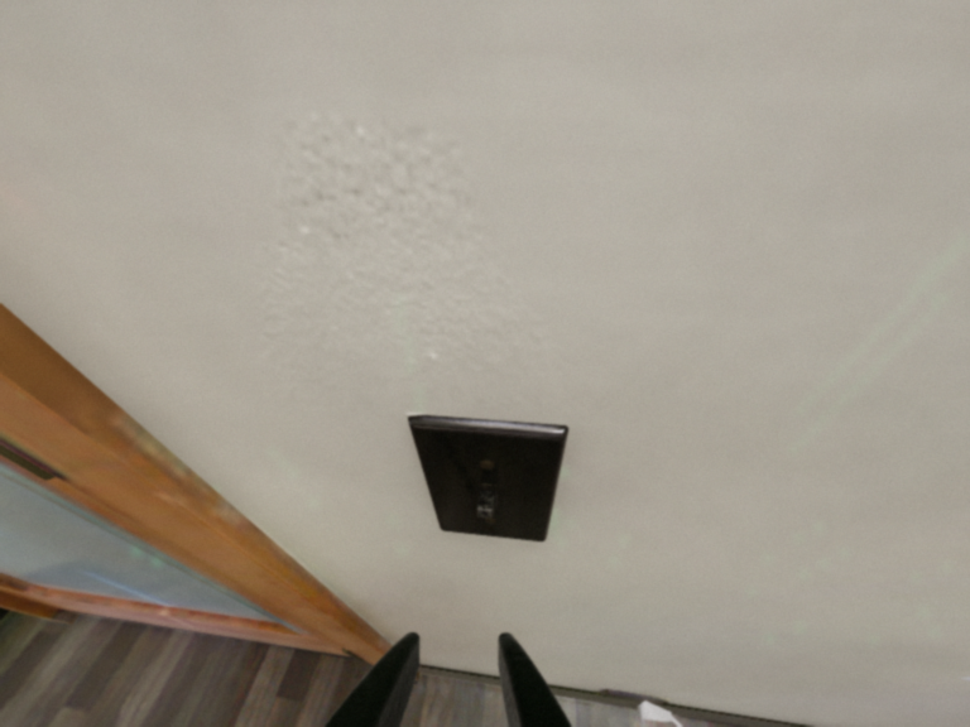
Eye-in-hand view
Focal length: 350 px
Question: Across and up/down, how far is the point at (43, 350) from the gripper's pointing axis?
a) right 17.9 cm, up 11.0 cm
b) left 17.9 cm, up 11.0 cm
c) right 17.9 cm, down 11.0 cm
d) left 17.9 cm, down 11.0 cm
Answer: b)

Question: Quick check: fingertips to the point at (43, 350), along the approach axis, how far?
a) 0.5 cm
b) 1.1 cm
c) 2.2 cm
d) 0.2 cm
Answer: c)

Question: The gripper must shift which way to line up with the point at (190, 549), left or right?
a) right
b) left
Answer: b)

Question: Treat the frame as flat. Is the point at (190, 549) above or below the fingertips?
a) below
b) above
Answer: b)

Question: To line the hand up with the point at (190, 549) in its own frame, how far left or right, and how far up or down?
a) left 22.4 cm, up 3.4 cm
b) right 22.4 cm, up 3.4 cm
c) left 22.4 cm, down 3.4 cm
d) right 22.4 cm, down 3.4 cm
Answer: c)

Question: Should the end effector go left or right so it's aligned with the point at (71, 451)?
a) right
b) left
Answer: b)

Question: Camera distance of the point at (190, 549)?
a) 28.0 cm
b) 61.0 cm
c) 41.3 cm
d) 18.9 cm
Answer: a)

